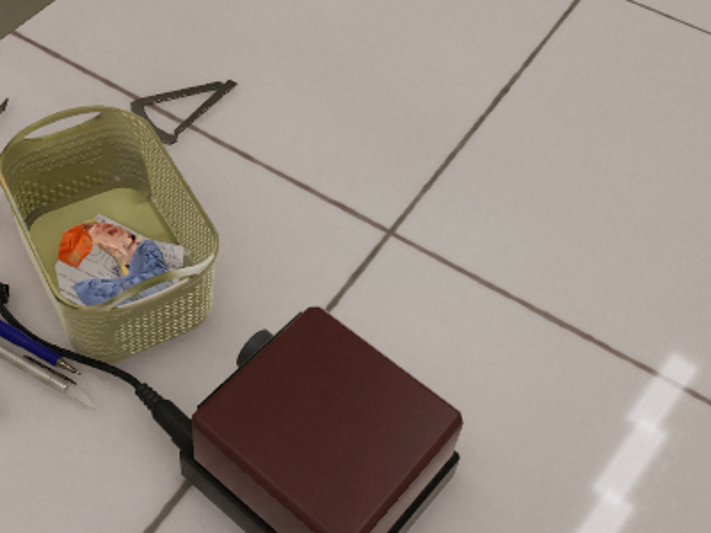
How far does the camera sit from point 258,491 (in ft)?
2.163

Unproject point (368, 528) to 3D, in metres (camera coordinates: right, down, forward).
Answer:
(0.008, 0.160, 0.639)

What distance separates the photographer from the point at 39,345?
2.573ft

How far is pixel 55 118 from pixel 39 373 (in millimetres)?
205

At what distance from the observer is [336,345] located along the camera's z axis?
2.331ft

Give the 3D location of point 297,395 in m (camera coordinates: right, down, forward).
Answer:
(-0.039, 0.085, 0.685)

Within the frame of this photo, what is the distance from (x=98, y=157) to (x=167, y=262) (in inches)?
4.44

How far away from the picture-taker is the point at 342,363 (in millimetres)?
702

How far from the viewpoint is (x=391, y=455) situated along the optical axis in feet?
2.181

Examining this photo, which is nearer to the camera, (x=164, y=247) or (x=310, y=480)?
(x=310, y=480)

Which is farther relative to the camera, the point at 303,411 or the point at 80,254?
the point at 80,254

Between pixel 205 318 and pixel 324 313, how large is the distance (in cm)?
13.3

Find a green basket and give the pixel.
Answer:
[36,183]

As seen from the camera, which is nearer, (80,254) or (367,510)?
(367,510)

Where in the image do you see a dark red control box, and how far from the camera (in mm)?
(368, 468), 658 mm

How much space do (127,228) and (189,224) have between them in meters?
0.079

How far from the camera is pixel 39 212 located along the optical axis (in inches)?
34.16

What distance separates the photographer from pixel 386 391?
692 mm

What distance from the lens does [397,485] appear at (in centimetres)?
65.4
